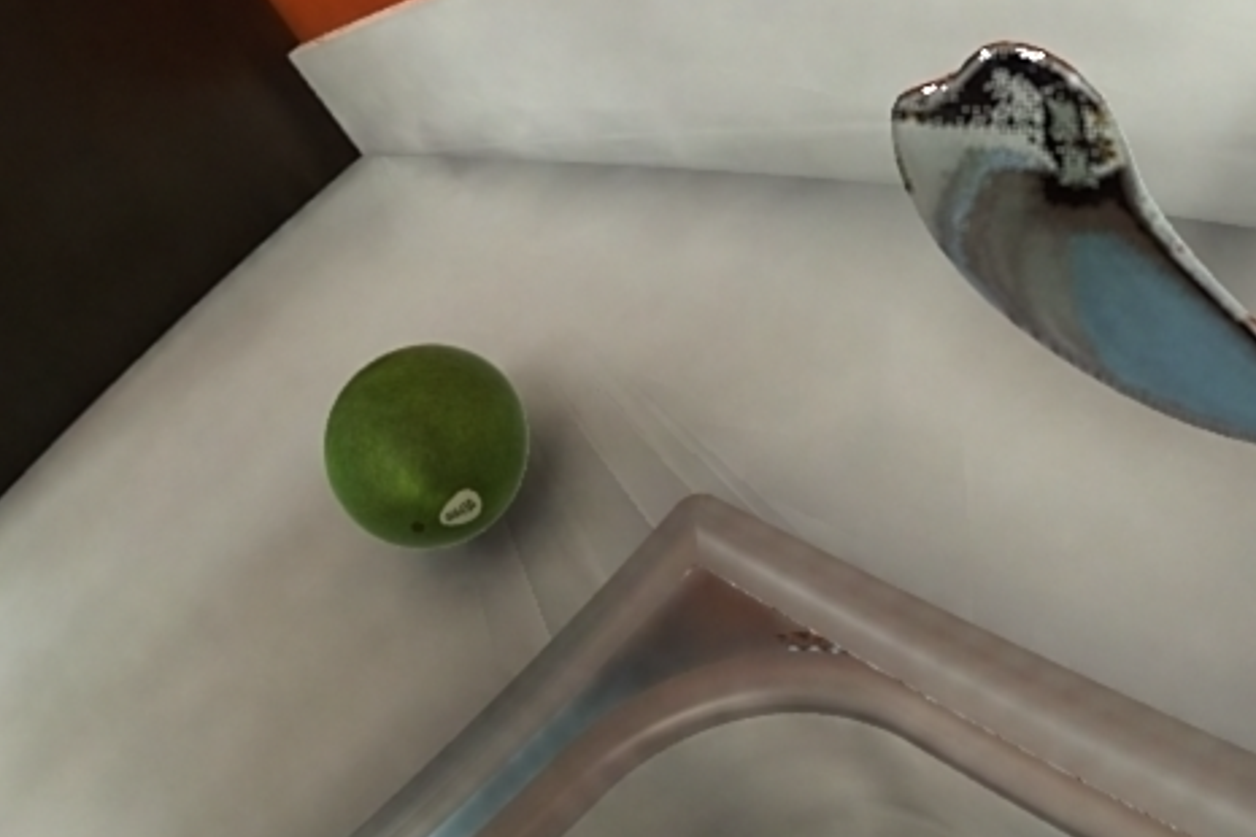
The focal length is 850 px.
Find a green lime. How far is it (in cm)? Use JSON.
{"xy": [457, 430], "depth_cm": 21.3}
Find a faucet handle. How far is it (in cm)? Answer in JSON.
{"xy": [1097, 295], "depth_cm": 8.1}
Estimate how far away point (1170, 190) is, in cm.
16.7
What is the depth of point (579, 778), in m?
0.160
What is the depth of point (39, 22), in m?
0.537
